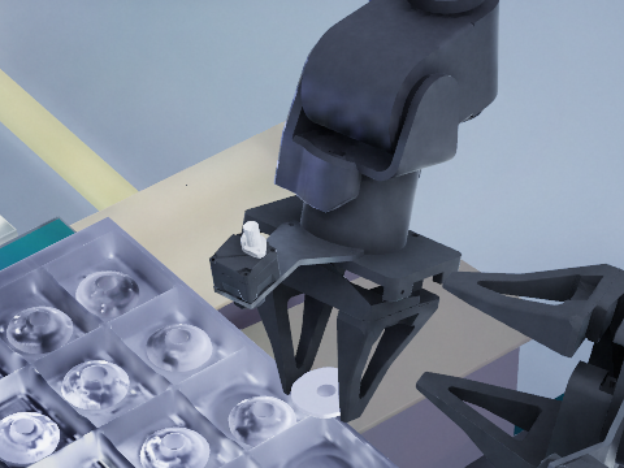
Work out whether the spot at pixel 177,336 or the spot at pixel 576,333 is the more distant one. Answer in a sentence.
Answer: Between the spot at pixel 177,336 and the spot at pixel 576,333, the one lying at greater depth is the spot at pixel 177,336.
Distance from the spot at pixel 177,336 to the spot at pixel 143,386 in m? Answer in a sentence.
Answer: The segment joining the spot at pixel 143,386 and the spot at pixel 177,336 has a length of 0.04 m.
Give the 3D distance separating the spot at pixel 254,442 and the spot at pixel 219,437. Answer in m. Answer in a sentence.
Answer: The actual distance between the spot at pixel 254,442 and the spot at pixel 219,437 is close to 0.02 m.
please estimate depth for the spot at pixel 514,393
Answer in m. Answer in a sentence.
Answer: Along the camera's viewing axis, the spot at pixel 514,393 is 1.25 m out.
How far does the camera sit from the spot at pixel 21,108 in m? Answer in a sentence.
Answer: Looking through the camera, the spot at pixel 21,108 is about 2.95 m away.
